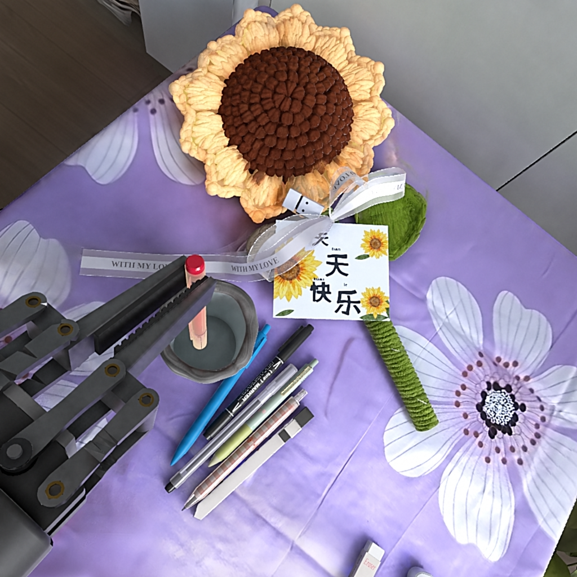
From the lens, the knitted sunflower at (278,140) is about 39 cm away.
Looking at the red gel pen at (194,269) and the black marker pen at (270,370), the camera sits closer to the red gel pen.
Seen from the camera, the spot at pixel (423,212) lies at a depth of 45 cm.
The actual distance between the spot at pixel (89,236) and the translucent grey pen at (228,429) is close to 22 cm.
